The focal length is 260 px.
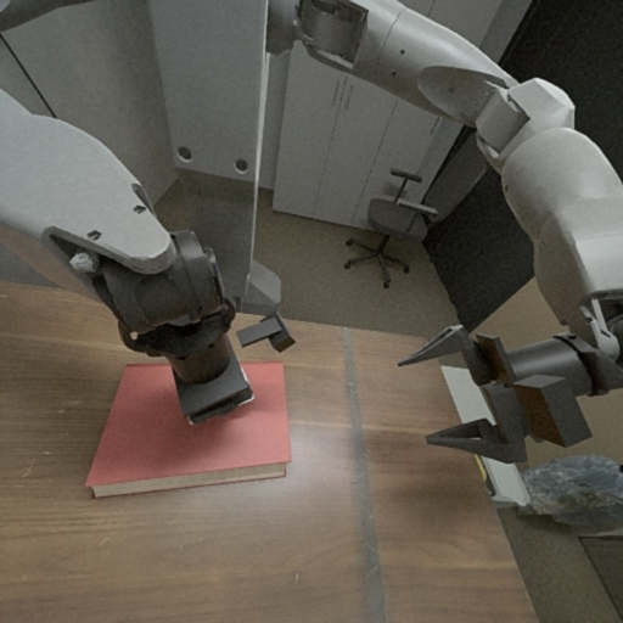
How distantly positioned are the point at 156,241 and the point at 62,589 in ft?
1.25

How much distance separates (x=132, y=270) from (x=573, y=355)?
367mm

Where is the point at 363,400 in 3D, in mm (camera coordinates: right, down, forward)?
(96, 166, 480)

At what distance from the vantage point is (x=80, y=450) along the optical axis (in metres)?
0.34

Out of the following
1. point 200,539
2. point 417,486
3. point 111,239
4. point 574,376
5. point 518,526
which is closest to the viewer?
point 111,239

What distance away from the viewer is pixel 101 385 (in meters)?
0.40

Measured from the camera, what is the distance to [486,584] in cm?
34.4

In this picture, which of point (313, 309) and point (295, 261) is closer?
point (313, 309)

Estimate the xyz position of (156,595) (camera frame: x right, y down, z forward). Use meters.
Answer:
(-0.166, 0.304, 0.276)

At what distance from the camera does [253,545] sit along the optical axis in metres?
0.32

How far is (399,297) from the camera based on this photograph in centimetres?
212.5

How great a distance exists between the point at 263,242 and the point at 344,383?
1910 mm

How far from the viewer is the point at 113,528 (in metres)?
0.30

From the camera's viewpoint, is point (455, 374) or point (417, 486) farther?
point (455, 374)

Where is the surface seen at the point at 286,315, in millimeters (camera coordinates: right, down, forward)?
(-167, 28, 1723)

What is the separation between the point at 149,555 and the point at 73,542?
3.27 inches

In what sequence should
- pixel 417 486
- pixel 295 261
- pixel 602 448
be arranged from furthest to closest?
pixel 295 261 → pixel 602 448 → pixel 417 486

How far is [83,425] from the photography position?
1.180 ft

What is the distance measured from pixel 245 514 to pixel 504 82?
80.2cm

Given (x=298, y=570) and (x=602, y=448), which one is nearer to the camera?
(x=298, y=570)

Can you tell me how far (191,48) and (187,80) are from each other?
0.05 metres

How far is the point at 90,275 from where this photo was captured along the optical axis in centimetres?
22.3

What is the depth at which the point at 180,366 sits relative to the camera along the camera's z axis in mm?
237
